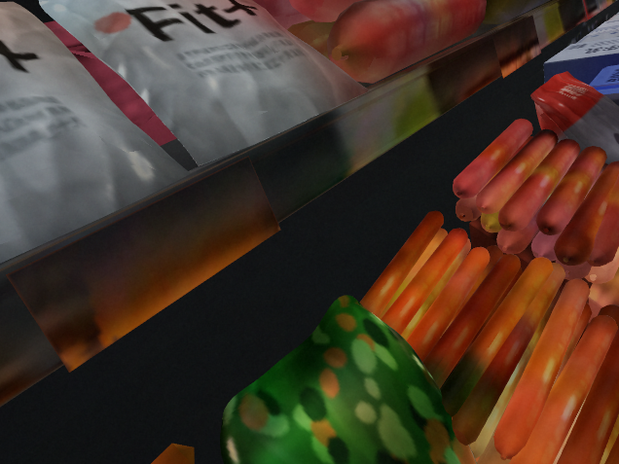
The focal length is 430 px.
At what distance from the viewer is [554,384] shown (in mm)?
282

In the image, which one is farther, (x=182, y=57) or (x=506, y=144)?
(x=506, y=144)

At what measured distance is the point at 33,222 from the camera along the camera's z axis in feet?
0.45

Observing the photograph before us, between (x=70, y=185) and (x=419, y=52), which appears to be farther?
(x=419, y=52)

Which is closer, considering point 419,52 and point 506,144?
point 419,52

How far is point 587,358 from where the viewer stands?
0.29m

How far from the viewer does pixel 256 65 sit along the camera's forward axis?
0.685ft

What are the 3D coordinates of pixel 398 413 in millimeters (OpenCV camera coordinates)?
(49, 100, 243)

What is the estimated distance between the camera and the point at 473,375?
27.0 cm

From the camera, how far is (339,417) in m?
0.24

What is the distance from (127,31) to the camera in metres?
0.20

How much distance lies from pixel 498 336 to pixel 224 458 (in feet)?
0.62

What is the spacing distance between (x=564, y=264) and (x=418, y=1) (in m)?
0.24

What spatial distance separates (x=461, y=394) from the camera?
0.856 ft

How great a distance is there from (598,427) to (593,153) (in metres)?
0.33

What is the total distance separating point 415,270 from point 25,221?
0.995 feet

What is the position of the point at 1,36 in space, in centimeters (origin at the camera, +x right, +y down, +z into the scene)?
(-12.6, -8.0, 17.5)
